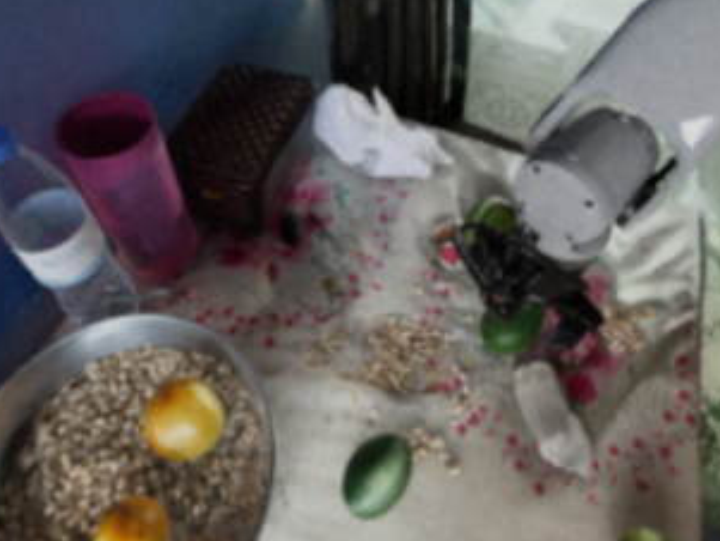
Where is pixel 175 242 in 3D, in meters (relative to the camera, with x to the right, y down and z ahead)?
(-0.232, -0.043, 0.711)

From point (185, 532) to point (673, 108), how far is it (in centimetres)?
54.5

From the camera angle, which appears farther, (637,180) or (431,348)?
(431,348)

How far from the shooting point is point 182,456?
561 mm

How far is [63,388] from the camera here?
2.058 feet

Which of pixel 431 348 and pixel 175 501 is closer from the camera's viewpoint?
pixel 175 501

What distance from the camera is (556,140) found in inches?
16.94

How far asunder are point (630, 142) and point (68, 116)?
1.788 feet

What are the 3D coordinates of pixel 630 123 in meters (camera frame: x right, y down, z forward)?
(0.210, -0.118, 0.425)

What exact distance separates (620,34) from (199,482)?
21.46 inches

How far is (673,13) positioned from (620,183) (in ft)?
0.40

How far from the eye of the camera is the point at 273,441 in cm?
54.9

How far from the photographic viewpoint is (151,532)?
0.51 m

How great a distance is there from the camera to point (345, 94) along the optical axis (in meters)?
0.77

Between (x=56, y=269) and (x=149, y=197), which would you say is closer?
(x=56, y=269)

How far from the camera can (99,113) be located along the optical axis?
0.60 m

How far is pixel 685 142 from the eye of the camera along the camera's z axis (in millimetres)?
379
